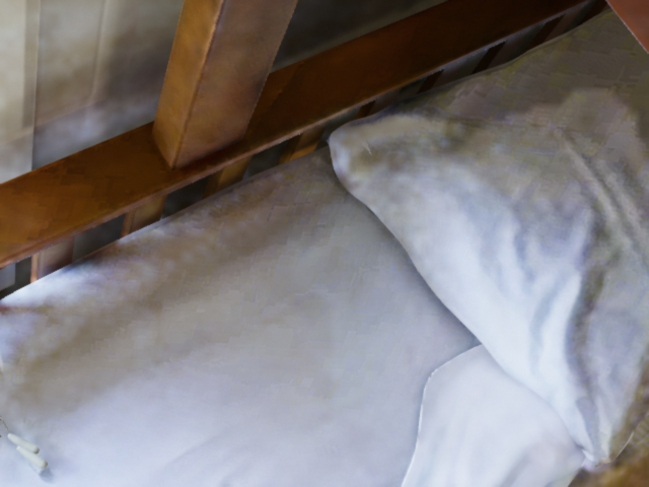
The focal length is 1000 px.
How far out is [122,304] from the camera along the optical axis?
3.022 ft

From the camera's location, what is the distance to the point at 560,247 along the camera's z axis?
0.952 metres

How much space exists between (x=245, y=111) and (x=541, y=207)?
30.1cm

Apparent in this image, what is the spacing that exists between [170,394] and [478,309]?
0.315 meters

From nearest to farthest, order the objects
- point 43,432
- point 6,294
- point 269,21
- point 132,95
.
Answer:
point 269,21, point 43,432, point 132,95, point 6,294

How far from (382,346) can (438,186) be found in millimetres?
176

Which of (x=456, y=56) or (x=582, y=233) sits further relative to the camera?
(x=456, y=56)

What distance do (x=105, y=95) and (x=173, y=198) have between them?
36.0 centimetres

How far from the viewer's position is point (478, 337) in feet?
3.364

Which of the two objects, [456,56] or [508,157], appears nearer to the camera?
[508,157]

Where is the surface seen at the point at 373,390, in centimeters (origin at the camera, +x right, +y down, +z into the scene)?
(4.9, 14.6, 100.1)

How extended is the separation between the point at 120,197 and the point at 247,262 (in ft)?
0.545

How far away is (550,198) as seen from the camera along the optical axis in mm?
963

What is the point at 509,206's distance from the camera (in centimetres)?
96.0

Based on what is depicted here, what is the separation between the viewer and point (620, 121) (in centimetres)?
101.4

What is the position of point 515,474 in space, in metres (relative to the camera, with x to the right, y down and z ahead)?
(0.178, 0.215, 0.935)

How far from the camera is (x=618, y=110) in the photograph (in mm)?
1019

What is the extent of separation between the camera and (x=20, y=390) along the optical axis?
868 mm

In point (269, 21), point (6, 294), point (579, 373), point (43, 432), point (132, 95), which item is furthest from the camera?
point (6, 294)

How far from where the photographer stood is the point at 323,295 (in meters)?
1.014

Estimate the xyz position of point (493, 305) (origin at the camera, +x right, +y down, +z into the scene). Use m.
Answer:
(0.166, 0.061, 0.989)

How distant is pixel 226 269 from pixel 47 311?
0.173 m

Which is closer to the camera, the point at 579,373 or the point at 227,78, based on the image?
the point at 227,78
